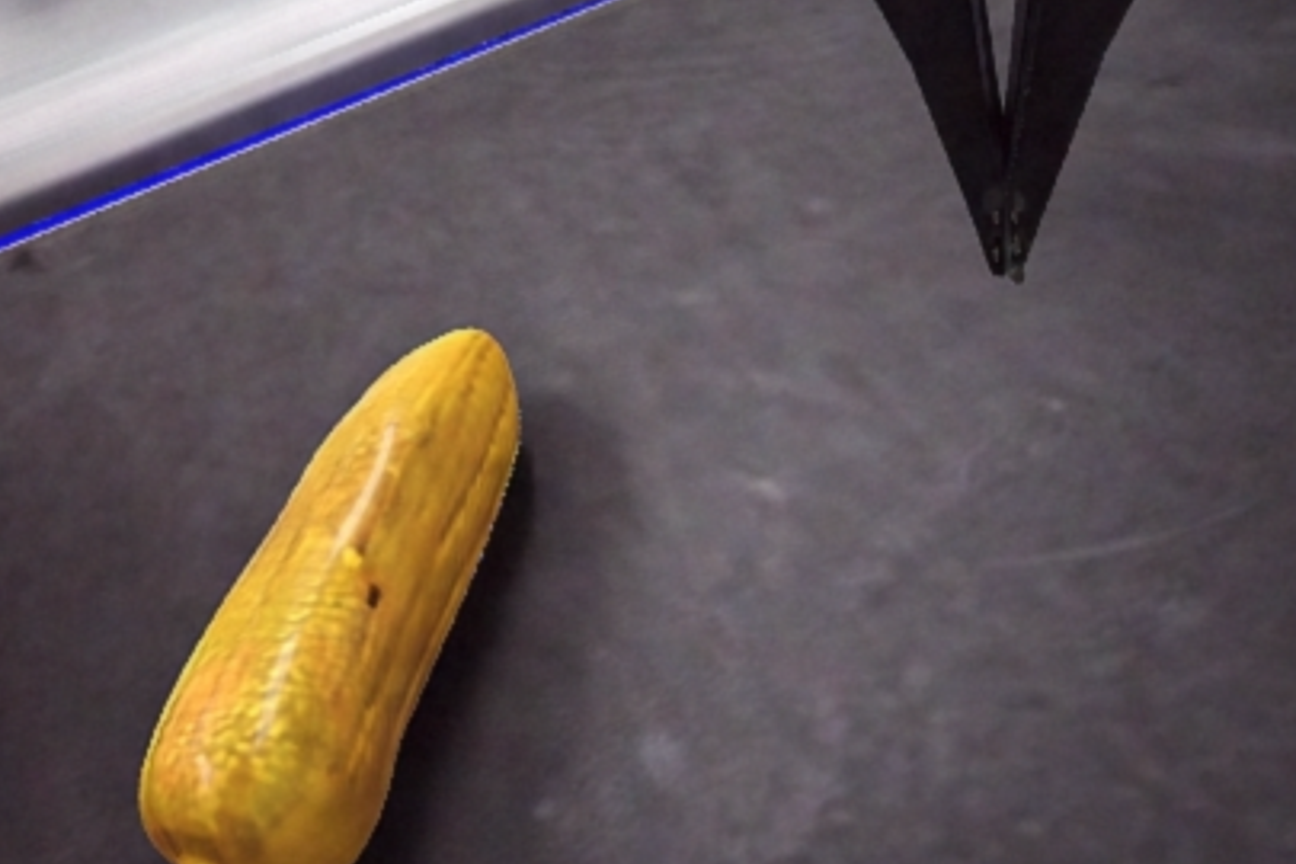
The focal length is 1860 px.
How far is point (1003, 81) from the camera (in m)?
0.470
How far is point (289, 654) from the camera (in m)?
0.319
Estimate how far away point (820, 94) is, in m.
0.472
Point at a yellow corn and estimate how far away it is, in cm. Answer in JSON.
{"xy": [395, 568], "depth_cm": 34.0}
